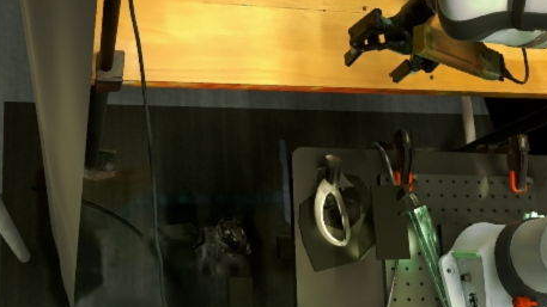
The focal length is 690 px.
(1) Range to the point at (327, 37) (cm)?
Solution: 121.8 centimetres
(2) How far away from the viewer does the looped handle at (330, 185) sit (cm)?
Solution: 112.6 centimetres
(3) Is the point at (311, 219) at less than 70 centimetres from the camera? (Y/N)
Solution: N
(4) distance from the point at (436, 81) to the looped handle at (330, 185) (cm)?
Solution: 30.3 centimetres
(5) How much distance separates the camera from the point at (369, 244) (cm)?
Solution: 111.3 centimetres
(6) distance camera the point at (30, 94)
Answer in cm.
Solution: 190.3 centimetres
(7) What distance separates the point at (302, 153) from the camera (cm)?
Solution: 116.7 centimetres
